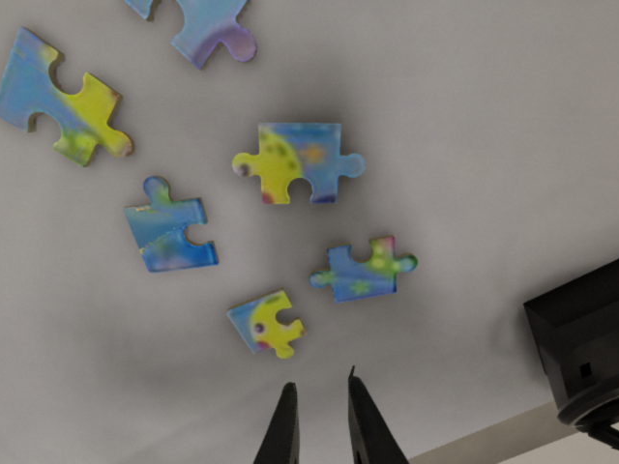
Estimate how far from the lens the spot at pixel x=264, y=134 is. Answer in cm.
9.2 centimetres
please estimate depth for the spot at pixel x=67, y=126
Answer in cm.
8.6 centimetres
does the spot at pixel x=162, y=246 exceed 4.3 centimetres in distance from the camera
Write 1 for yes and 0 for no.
1
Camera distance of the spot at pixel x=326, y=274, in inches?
4.6 inches
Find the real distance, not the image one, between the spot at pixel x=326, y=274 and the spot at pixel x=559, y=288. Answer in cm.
12.0 centimetres
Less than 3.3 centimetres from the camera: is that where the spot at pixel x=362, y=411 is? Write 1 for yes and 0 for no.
0
